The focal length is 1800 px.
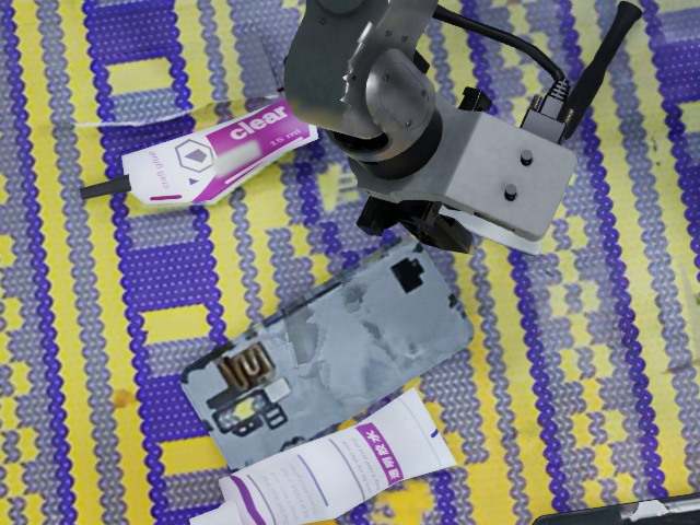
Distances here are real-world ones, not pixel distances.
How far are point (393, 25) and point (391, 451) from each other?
25.9 centimetres

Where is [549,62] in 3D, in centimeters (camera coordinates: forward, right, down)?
(93.1, 10.3, -10.3)

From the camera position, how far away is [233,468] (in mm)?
1020

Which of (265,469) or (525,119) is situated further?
(265,469)

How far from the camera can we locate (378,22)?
2.814 feet

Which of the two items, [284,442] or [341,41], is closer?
[341,41]

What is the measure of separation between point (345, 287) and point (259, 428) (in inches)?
3.76

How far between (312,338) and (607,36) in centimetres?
24.9

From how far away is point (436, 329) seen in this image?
1.034m

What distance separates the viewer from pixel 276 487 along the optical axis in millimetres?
1001

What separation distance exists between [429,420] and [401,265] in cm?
9.5

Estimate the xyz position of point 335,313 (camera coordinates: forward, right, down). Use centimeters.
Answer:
(104.0, -0.9, 2.9)

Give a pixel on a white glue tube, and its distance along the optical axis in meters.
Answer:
(349,475), 1.002 meters

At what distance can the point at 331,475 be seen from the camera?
1.002m

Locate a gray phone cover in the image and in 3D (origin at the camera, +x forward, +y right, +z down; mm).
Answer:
(303,361), at (1035, -27, 57)

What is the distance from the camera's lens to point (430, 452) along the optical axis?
100.5cm

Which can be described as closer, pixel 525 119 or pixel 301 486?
pixel 525 119

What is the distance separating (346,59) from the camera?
0.856 metres

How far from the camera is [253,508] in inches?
39.39
